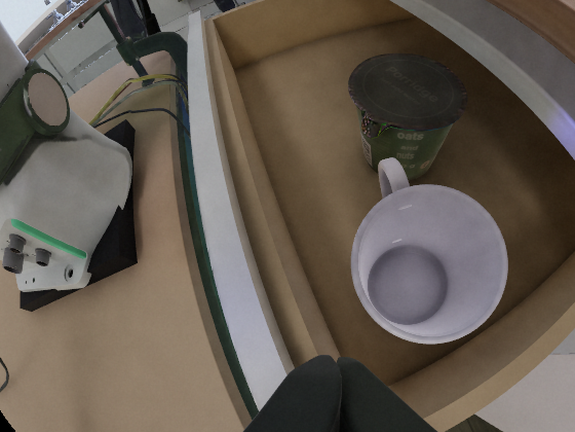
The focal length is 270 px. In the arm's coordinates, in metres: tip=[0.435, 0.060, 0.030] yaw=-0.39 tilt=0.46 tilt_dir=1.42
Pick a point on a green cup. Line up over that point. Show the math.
Green cup: pixel (388, 91)
Going straight down, the gripper lands at: (347, 348)
Offset right in the image ≈ 0.040 m
Offset up in the image ≈ 0.170 m
Image right, in the arm's axes = (cos(yaw), sin(yaw)) = (cos(-0.39), sin(-0.39)) = (0.925, -0.380)
Image up, in the arm's axes = (-sin(yaw), cos(yaw)) = (0.380, 0.925)
Move = offset right × image right + offset up × image up = 0.040 × (0.925, -0.380) + 0.170 × (0.380, 0.925) = (0.102, 0.142) m
Goal = tip + move = (0.435, 0.060) + (0.102, 0.142) = (0.537, 0.202) m
Distance to move = √(0.102² + 0.142²) = 0.175 m
Lined up to begin with (within 0.02 m)? 0.175 ≥ 0.02, so no
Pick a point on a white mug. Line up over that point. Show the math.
White mug: pixel (434, 244)
Going straight down, the gripper lands at: (347, 348)
Offset right in the image ≈ 0.067 m
Offset up in the image ≈ 0.072 m
Image right, in the arm's axes = (cos(yaw), sin(yaw)) = (cos(-0.39), sin(-0.39)) = (0.925, -0.380)
Image up, in the arm's axes = (-sin(yaw), cos(yaw)) = (0.380, 0.925)
Move = offset right × image right + offset up × image up = 0.067 × (0.925, -0.380) + 0.072 × (0.380, 0.925) = (0.089, 0.041) m
Goal = tip + move = (0.435, 0.060) + (0.089, 0.041) = (0.524, 0.101) m
Distance to move = √(0.089² + 0.041²) = 0.098 m
Lined up to begin with (within 0.02 m)? 0.098 ≥ 0.02, so no
